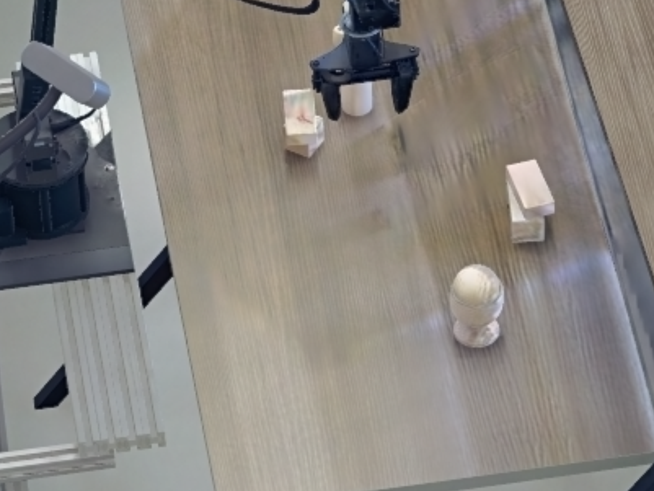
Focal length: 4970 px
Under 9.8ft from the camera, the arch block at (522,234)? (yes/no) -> No.
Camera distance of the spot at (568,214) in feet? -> 15.2
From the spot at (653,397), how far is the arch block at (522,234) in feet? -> 0.8
